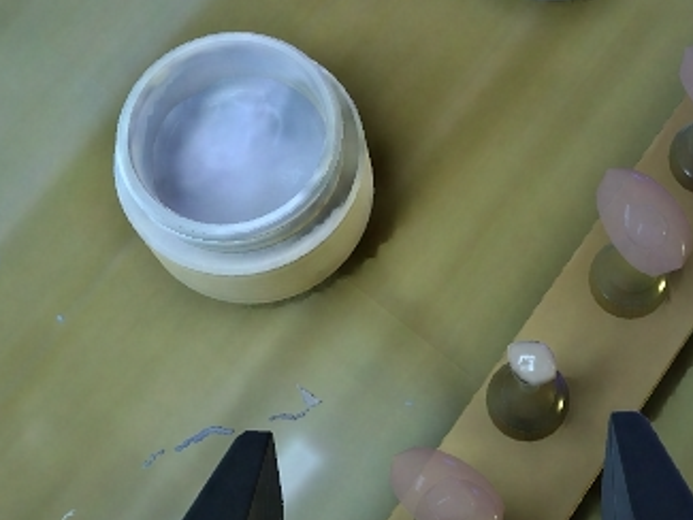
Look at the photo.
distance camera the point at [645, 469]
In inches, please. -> Depth: 4.5 inches.
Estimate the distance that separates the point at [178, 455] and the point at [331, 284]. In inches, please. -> Around 1.3 inches, point to point.
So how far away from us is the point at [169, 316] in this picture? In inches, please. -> Depth: 7.7 inches.
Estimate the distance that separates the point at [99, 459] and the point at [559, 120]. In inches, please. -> 3.3 inches
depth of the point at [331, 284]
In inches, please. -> The point at [331, 284] sits about 7.6 inches away.
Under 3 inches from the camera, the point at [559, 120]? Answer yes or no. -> No.
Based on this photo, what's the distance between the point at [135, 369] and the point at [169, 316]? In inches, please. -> It's about 0.4 inches.
